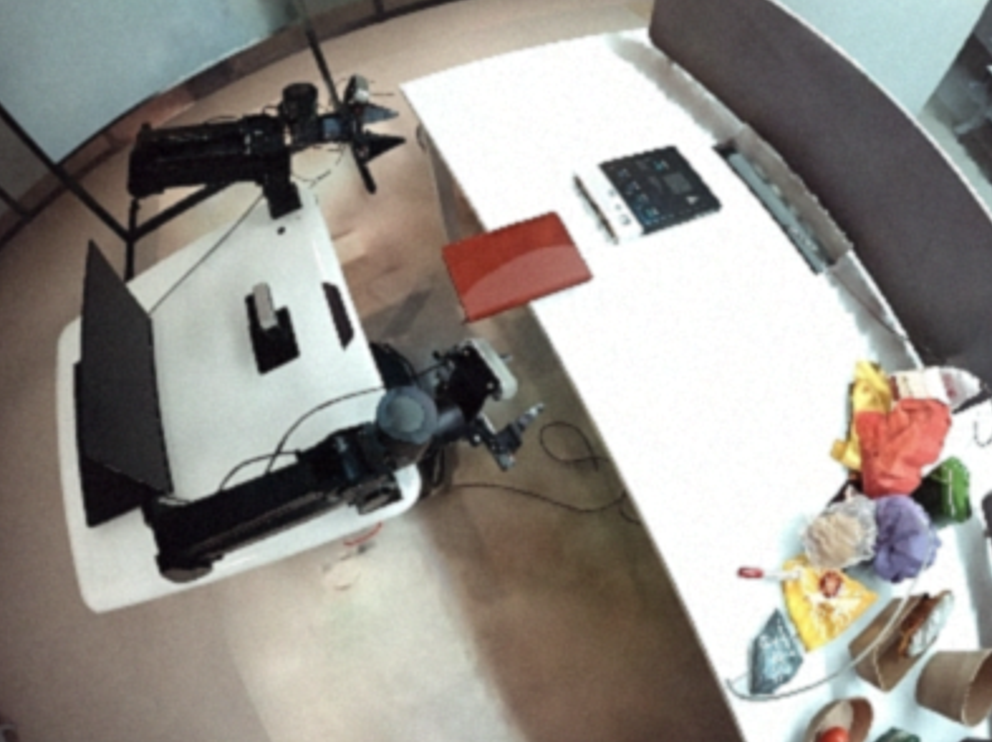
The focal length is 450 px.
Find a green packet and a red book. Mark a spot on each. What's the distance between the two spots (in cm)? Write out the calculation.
Green packet: at (945, 488), depth ≈ 44.5 cm
Red book: at (528, 258), depth ≈ 74.3 cm
Gap in the image plane ≈ 79.8 cm
Depth gap = 74.3 − 44.5 = 29.8 cm
Distance = √(gap in the image plane² + depth gap²) = √(79.8² + 29.8²) = 85.2 cm
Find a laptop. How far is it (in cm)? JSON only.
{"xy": [112, 329], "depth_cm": 57.7}
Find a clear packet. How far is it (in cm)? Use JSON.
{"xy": [829, 543], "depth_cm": 48.3}
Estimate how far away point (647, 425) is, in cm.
64.5
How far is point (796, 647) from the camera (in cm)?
47.1
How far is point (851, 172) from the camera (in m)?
0.63
